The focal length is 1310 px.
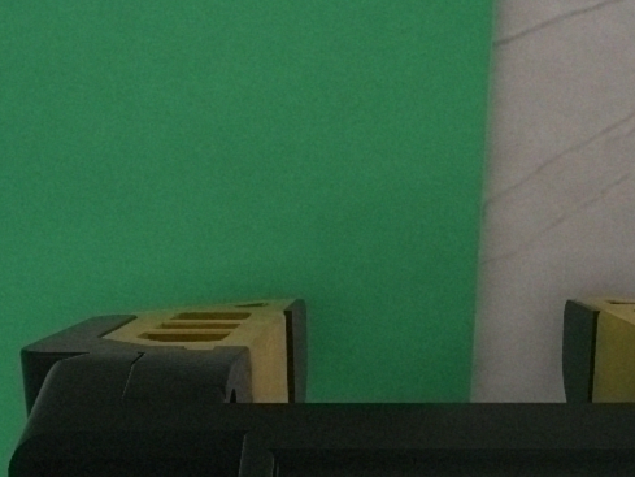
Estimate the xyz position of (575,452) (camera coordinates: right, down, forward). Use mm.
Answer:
(24, 20, 121)

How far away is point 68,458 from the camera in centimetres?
12.7

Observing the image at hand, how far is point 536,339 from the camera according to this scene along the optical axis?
0.782ft

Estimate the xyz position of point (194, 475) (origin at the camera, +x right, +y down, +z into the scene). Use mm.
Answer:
(-12, 23, 130)

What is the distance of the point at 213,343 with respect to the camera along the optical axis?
6.08 inches

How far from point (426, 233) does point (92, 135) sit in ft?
0.190

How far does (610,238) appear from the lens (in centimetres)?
22.5

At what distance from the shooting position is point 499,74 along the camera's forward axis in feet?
0.685

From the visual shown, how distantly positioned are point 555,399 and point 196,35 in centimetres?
9.8

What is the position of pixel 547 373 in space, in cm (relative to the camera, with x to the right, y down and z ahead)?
(4.3, 2.5, 24.3)

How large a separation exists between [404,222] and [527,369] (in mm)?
41

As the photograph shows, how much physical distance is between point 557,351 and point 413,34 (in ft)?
0.231

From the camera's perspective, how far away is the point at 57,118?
214mm

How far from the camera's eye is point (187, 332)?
0.166 m

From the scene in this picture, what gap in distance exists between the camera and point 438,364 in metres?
0.239

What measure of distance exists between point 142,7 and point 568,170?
75 mm

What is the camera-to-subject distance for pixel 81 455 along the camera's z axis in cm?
12.6
